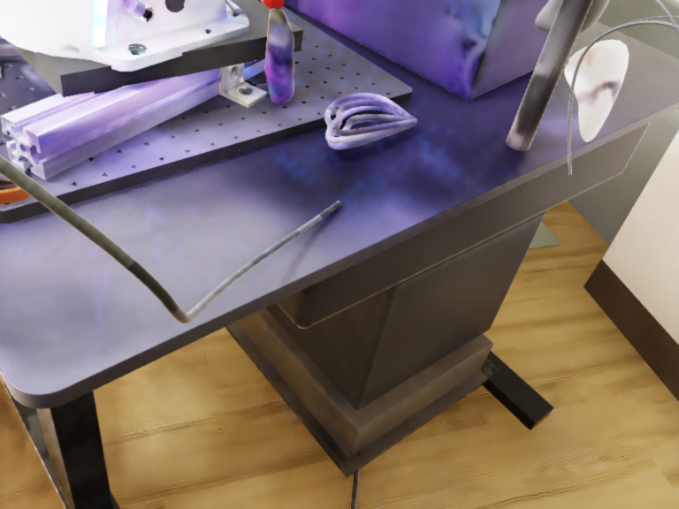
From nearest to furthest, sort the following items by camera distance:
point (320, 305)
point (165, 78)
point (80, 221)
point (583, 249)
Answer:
point (80, 221)
point (165, 78)
point (320, 305)
point (583, 249)

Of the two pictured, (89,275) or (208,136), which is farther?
(208,136)

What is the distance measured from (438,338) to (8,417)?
0.778 metres

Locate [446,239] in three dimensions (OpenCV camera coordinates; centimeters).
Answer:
(13.0, -1.9, 76.0)

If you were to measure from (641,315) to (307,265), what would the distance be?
1.245m

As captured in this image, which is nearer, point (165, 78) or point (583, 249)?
point (165, 78)

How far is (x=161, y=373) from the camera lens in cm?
124.0

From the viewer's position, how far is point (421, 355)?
3.606ft

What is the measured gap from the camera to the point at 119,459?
1095mm

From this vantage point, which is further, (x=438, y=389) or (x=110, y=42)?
(x=438, y=389)

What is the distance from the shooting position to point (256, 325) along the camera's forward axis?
3.983ft

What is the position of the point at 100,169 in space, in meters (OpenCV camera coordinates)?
(-0.196, -0.070, 0.515)

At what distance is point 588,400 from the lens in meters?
1.362

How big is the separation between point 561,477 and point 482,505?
0.185 meters

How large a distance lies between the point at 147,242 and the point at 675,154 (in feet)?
4.105

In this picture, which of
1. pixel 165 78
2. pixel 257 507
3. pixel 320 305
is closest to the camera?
pixel 165 78

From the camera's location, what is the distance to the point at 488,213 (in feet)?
2.598

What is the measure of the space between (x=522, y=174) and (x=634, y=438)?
3.006 ft

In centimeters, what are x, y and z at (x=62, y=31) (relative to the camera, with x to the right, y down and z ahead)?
(-22.4, -18.1, 50.8)

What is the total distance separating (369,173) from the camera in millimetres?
597

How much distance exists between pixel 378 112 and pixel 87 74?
307 mm

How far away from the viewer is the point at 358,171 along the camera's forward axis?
1.956ft

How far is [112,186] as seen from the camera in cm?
51.2
